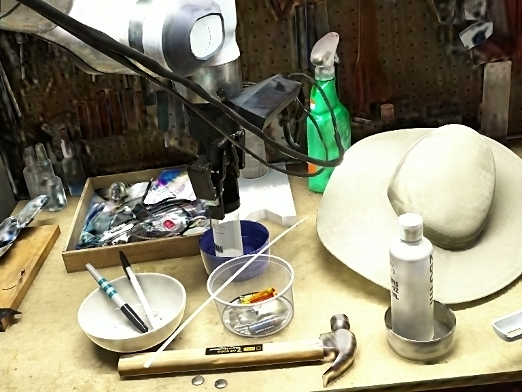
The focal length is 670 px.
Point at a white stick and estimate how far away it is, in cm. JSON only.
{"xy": [212, 297], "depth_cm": 86.2}
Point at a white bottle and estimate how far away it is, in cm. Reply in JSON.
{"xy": [407, 297], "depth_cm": 78.8}
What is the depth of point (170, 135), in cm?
129.4
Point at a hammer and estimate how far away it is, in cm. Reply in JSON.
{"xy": [225, 356], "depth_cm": 82.5}
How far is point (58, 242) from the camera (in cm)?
116.0
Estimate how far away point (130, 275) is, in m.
0.944
